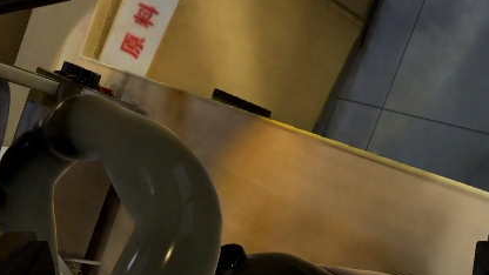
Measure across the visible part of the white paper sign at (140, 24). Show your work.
Actual span ≈ 10.6 cm
Opposite edges: (116, 14), (164, 35)
Span in pixels = √((164 − 116)² + (35 − 14)²) = 52 px
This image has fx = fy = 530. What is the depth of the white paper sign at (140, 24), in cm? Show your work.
Distance = focal length × actual span ÷ span in pixels = 530 × 10.6 ÷ 52 = 108.0 cm
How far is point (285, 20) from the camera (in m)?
1.275
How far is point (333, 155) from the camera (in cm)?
44.8
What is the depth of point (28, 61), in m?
1.328
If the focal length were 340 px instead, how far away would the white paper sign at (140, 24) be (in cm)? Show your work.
Distance = focal length × actual span ÷ span in pixels = 340 × 10.6 ÷ 52 = 69.3 cm
